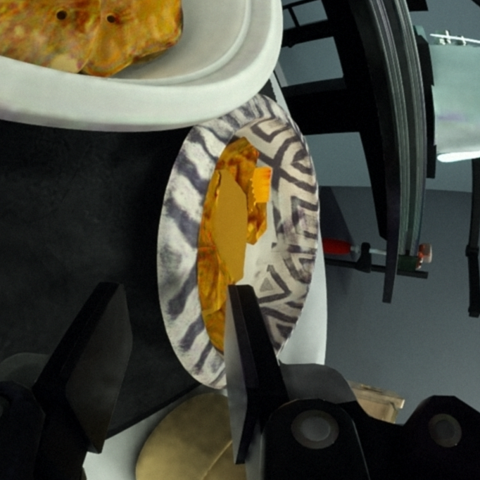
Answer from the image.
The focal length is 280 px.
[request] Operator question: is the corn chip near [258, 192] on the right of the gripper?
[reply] Yes
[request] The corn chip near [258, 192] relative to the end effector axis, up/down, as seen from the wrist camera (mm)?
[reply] 13 mm up
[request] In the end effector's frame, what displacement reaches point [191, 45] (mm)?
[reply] 3 mm to the right, then 81 mm up, then 42 mm forward
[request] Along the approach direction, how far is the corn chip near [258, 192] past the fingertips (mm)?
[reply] 109 mm
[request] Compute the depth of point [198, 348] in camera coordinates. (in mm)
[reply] 94 mm
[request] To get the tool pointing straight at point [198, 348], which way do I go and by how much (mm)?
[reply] 6 mm to the right, then 26 mm down
